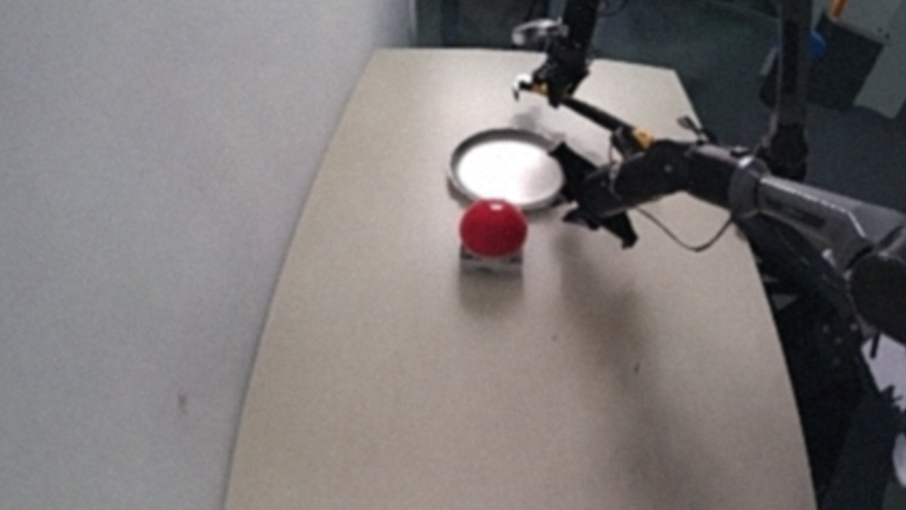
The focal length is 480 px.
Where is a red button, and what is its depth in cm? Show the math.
Location: (502, 248)
Edge pixels: (490, 270), (496, 199)
Span in the image = √((496 - 490)² + (270 - 199)²) = 71 px
Physical span ≈ 9.2 cm
Depth = focal length · physical span / span in the image = 480 · 9.2 / 71 = 62.2 cm
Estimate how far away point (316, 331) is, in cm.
56.3
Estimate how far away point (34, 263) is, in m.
0.19
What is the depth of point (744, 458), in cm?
51.9
